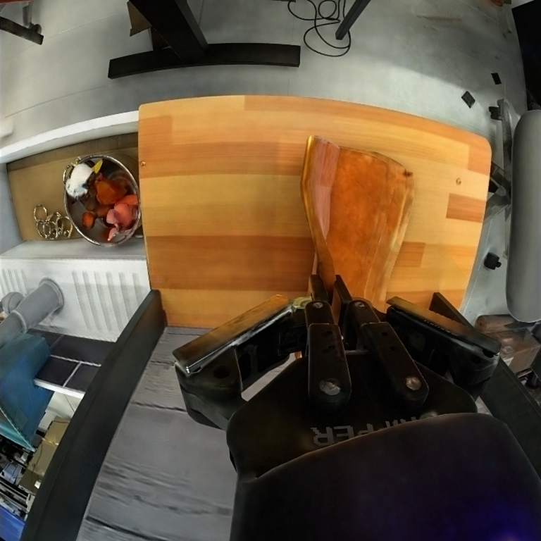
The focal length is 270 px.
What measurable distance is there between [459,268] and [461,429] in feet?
1.076

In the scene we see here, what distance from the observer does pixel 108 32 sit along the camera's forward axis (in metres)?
0.543

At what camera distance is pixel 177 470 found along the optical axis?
0.462 ft

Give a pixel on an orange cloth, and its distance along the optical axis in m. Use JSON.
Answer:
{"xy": [379, 201], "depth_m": 0.244}

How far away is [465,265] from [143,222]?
384 mm

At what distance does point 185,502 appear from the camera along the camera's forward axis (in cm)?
11.9

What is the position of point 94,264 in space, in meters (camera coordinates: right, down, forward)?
(-0.205, -0.007, 0.268)

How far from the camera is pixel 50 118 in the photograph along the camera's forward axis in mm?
643

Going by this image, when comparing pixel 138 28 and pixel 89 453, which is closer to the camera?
pixel 89 453

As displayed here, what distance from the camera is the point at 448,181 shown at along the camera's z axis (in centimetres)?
24.2

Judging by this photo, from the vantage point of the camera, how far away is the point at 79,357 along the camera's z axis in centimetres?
26.7

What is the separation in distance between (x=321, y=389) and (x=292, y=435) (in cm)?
1.5

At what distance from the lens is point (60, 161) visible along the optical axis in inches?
11.45

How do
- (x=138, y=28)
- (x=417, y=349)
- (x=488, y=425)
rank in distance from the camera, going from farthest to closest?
1. (x=138, y=28)
2. (x=417, y=349)
3. (x=488, y=425)

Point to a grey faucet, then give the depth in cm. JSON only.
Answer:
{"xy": [47, 293], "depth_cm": 25.8}

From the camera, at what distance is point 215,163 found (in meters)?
0.234

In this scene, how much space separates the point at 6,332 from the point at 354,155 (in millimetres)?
408

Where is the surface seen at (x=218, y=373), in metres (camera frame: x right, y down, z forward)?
(-0.017, 0.034, 0.082)

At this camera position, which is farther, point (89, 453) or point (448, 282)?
point (448, 282)
